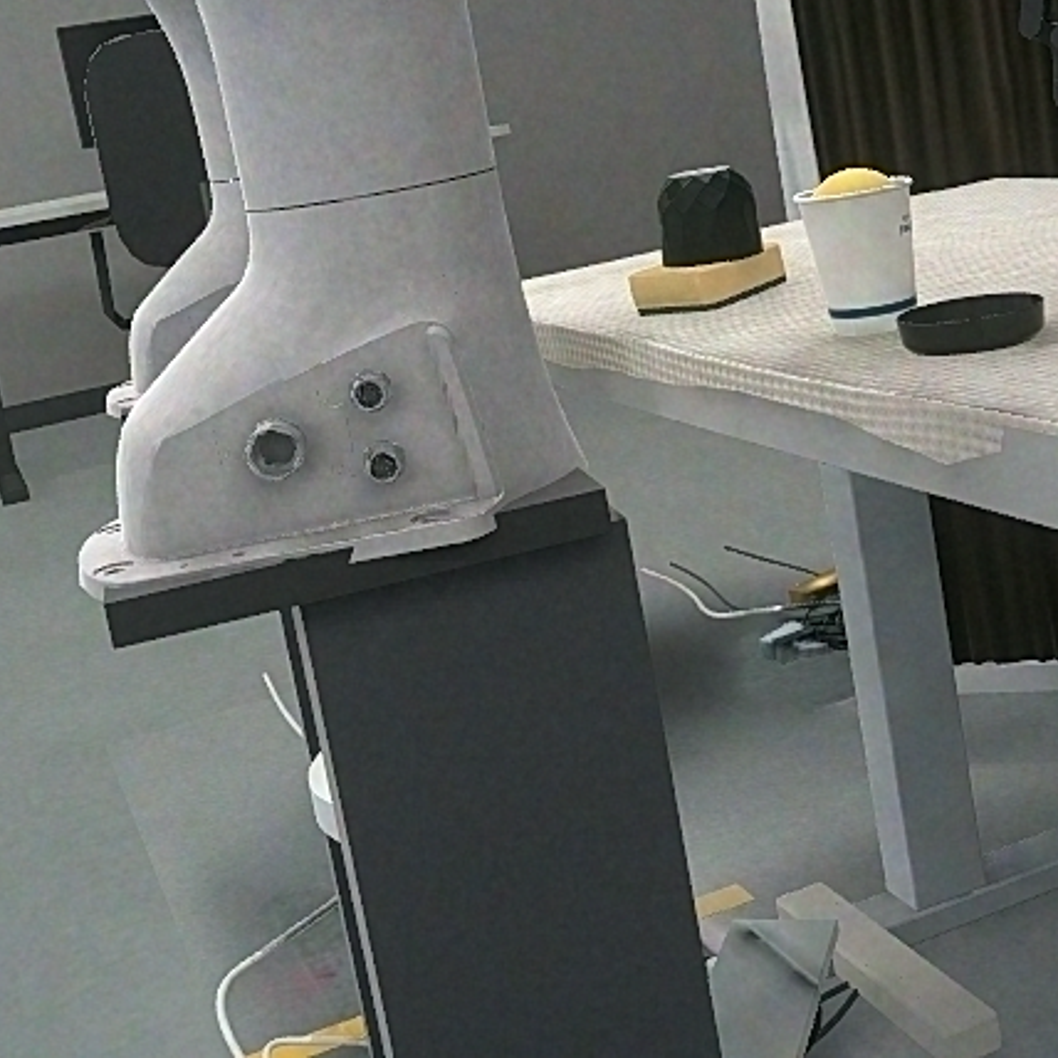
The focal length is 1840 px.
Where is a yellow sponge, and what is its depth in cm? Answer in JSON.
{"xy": [703, 292], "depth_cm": 131.1}
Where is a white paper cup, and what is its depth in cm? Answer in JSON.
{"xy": [859, 248], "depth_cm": 108.7}
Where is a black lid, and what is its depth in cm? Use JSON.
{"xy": [938, 320], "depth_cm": 105.8}
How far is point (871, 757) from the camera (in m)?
1.78
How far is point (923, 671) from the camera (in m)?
1.74
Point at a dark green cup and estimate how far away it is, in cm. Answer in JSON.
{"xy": [713, 211], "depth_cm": 132.5}
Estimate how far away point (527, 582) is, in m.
0.77
